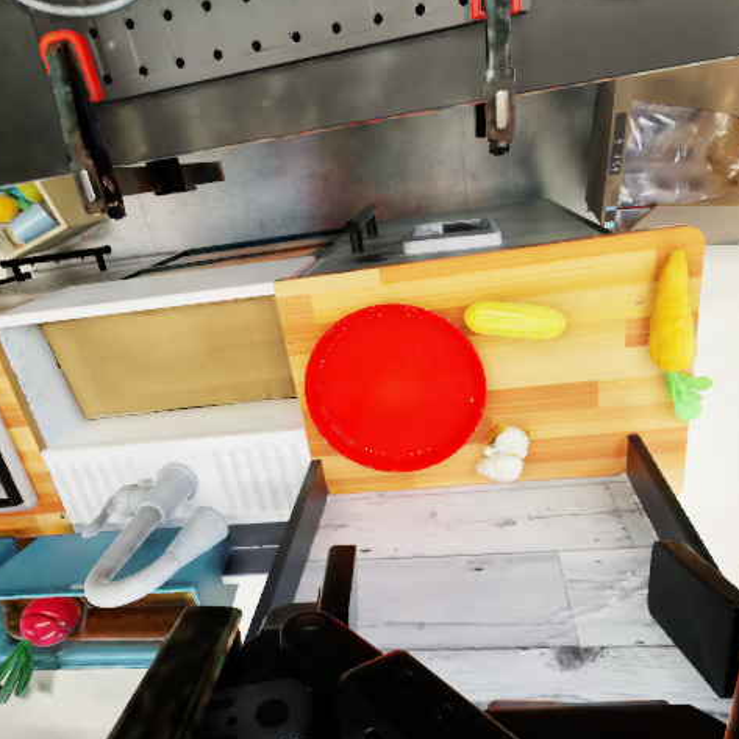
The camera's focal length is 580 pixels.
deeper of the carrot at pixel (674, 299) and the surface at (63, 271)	the surface at (63, 271)
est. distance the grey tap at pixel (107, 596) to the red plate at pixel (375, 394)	30.8 centimeters
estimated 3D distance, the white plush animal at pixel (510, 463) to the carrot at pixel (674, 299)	21.0 centimeters
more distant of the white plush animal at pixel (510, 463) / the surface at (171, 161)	the white plush animal at pixel (510, 463)
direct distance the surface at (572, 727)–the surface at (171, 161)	50.7 centimeters
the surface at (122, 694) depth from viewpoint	163.9 centimeters
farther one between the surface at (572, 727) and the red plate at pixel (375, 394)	the red plate at pixel (375, 394)
